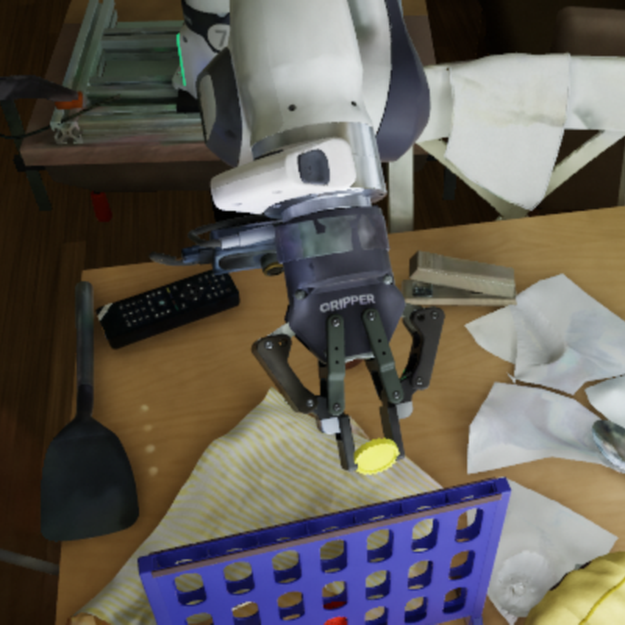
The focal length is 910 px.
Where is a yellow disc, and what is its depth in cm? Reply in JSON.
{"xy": [377, 457], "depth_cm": 62.2}
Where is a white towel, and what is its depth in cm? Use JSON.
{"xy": [530, 114], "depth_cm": 117.6}
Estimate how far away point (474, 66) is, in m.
1.14
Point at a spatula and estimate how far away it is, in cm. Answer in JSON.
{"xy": [75, 500], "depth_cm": 90.5}
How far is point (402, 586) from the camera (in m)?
0.72
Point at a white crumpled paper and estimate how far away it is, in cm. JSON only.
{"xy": [525, 419], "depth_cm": 96.2}
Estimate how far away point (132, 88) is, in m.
1.32
